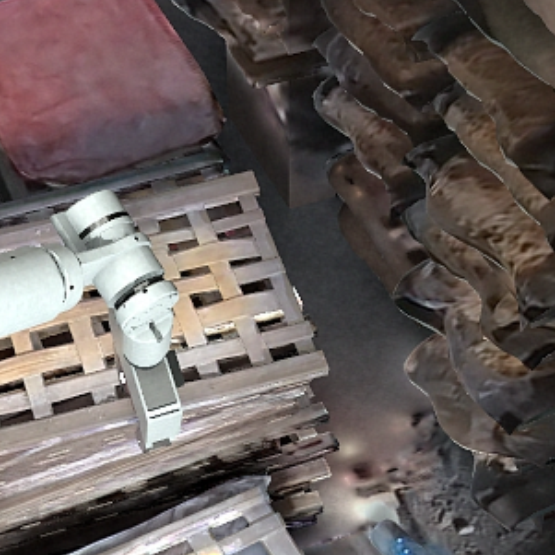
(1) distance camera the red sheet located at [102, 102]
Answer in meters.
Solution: 2.58 metres
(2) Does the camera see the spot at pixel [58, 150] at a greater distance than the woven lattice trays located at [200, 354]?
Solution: yes
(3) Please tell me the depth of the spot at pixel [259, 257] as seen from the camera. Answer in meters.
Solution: 2.17 metres
